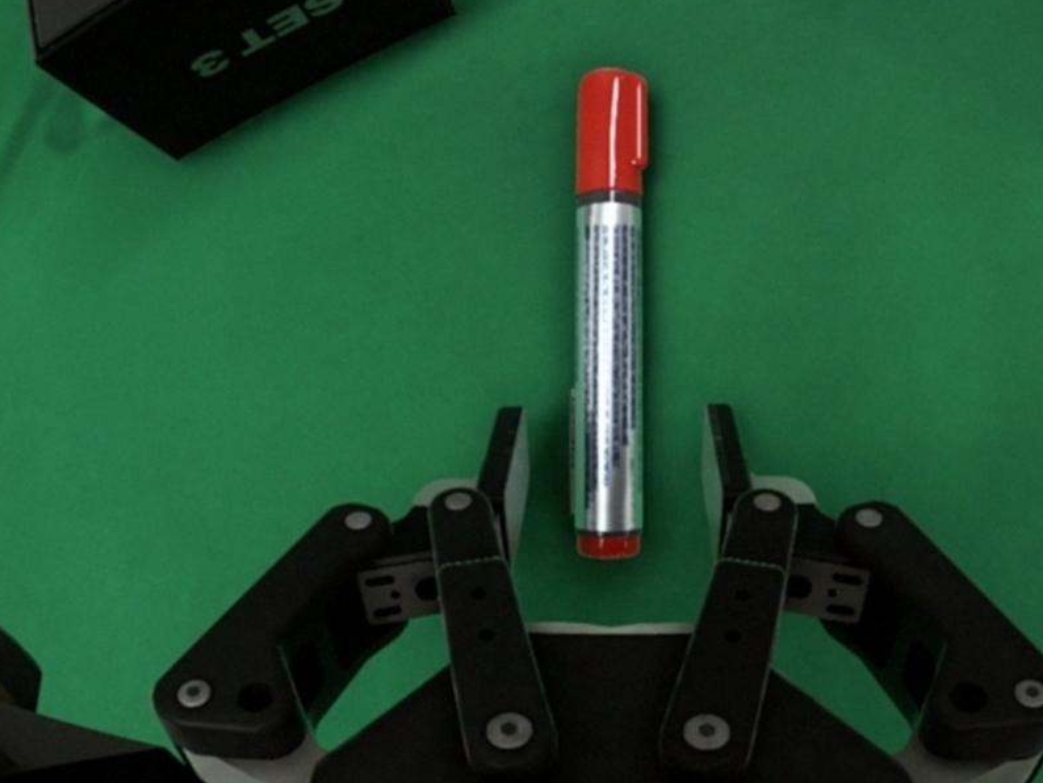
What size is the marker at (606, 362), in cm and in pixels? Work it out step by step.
True span ≈ 12.6 cm
Endpoints: (604, 558), (611, 68)
Apparent span = √((611 - 604)² + (558 - 68)²) = 490 px
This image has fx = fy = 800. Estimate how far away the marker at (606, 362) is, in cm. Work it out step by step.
Depth = focal length · true span / apparent span = 800 · 12.6 / 490 = 20.6 cm
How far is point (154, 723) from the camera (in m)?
0.191
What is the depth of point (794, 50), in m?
0.231
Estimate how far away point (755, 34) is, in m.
0.232
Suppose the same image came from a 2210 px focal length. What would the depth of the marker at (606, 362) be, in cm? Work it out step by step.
Depth = focal length · true span / apparent span = 2210 · 12.6 / 490 = 56.8 cm
